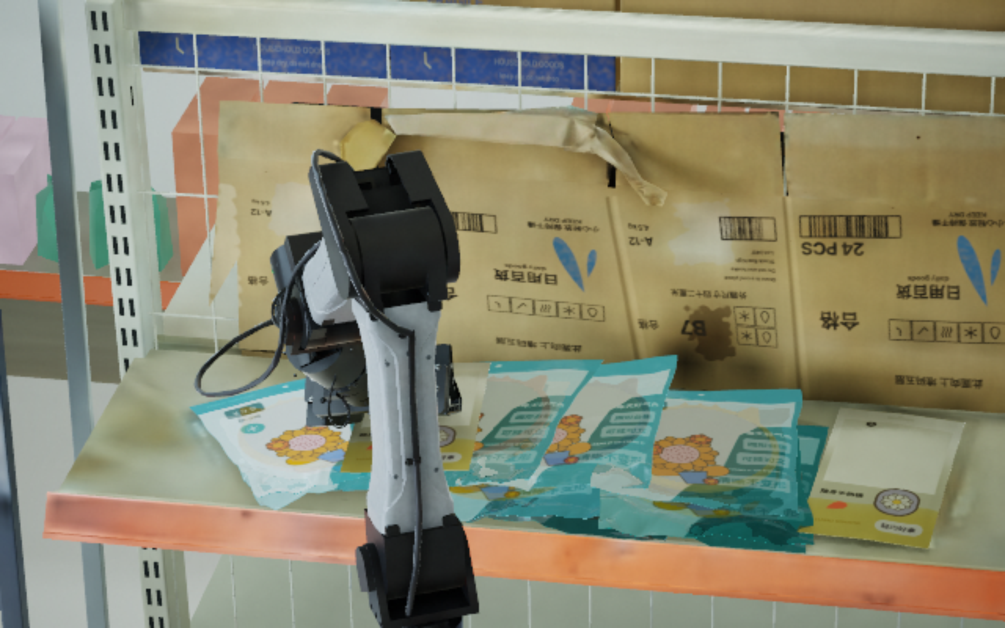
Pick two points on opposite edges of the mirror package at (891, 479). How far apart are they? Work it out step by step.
Actual span ≈ 12.0 cm
Endpoints: (822, 460), (943, 495)
Span in pixels = sqrt((943 - 822)^2 + (495 - 460)^2) = 126 px
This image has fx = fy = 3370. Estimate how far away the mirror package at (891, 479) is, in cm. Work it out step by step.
Distance from the camera = focal length * actual span / span in pixels = 3370 * 12.0 / 126 = 321.0 cm
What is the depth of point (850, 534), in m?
2.959
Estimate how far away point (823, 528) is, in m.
2.970
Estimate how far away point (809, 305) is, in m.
3.115
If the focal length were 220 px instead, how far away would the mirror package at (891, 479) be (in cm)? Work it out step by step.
Distance from the camera = focal length * actual span / span in pixels = 220 * 12.0 / 126 = 21.0 cm
